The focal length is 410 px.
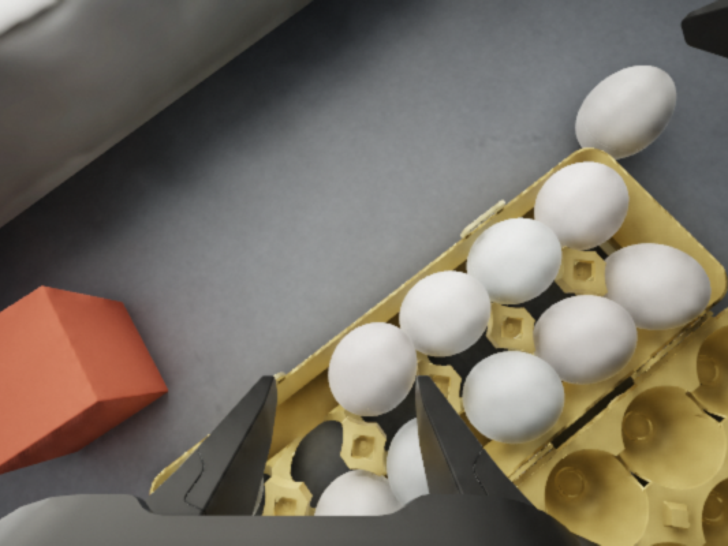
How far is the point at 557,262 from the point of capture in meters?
0.180

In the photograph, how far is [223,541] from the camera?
2.5 cm

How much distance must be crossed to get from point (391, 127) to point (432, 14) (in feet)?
0.273

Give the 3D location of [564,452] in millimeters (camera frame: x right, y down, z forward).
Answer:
(86, 77, 177)

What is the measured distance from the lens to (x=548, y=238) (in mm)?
176

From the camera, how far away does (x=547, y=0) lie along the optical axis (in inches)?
10.27

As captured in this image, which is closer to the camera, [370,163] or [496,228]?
[496,228]

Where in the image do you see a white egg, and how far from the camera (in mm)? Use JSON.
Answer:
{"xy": [429, 307], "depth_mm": 178}

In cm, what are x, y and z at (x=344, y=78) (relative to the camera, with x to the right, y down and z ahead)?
(-1.2, -12.3, 26.0)

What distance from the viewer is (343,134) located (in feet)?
0.830

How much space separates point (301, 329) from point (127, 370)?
0.088 m

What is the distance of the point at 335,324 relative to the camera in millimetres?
230

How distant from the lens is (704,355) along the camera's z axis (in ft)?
0.671

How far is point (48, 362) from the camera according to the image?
179 millimetres

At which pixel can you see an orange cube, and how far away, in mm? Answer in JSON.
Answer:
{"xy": [30, 380], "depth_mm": 178}

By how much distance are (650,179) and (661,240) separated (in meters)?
0.050

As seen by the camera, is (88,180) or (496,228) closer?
(496,228)

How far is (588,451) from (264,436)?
0.152m
